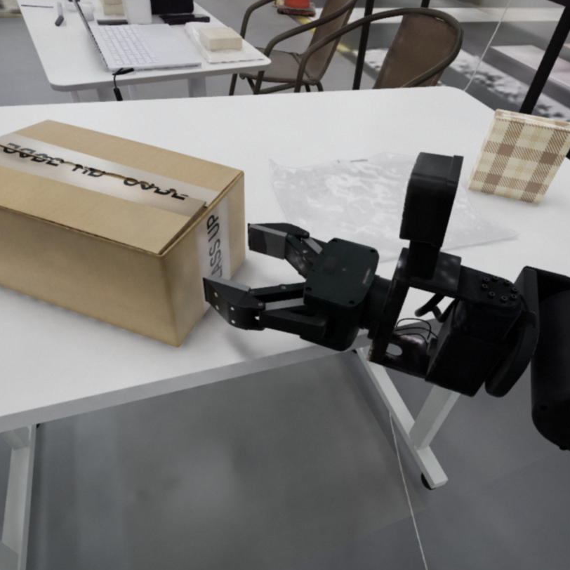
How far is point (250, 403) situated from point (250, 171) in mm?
805

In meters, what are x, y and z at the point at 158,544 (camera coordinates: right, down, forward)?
(-0.289, 0.596, 0.963)

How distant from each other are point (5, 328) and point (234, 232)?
0.718 ft

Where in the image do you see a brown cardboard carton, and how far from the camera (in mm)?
[150,217], 341 mm

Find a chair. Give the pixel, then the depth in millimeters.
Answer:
(420, 64), 1728 millimeters

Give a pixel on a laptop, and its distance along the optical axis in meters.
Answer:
(162,53), 1.242 meters

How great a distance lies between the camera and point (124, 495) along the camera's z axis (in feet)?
3.410

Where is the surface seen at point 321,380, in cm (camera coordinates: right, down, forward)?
(11.3, 29.6, 131.0)

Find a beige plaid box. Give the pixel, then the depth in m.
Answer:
[517, 141], 0.550 m

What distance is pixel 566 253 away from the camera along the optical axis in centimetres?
51.4

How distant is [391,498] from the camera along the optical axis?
3.469ft

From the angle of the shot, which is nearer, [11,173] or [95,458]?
[11,173]

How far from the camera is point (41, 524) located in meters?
0.985

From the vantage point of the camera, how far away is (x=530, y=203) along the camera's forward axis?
23.44 inches

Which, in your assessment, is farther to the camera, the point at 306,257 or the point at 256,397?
the point at 256,397

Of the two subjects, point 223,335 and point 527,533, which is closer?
point 223,335

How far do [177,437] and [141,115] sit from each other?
0.813m

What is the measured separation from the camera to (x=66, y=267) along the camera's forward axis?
36.1 centimetres

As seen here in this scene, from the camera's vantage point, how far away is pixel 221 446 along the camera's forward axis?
114.0cm

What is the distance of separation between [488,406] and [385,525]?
1.658 ft

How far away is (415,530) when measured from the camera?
1.005 meters
